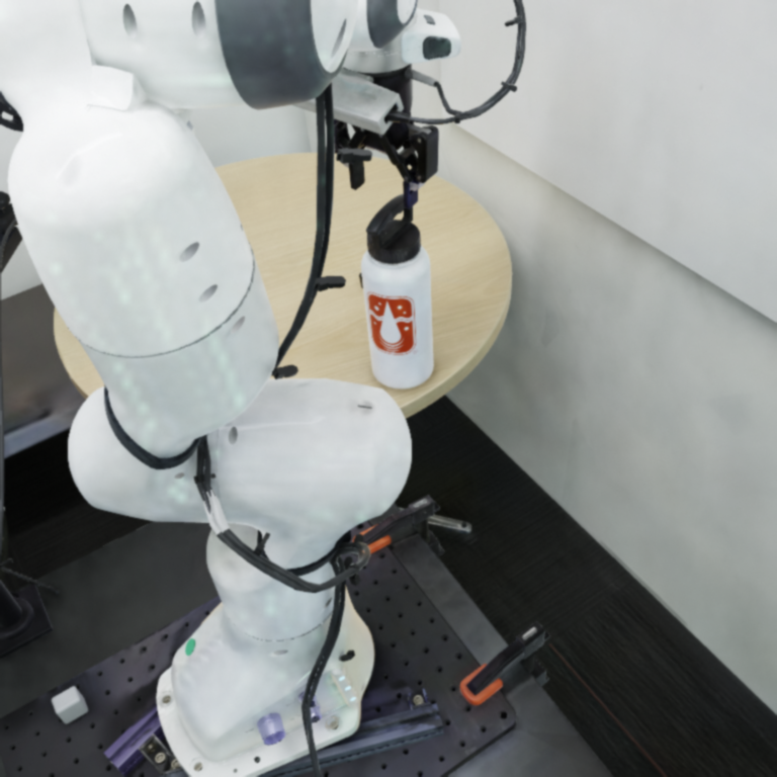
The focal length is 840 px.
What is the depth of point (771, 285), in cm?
104.1
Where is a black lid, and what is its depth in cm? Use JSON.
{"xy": [386, 231], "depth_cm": 106.9}
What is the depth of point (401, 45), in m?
0.849
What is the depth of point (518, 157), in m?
1.360
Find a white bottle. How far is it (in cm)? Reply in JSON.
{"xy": [413, 355], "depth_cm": 115.6}
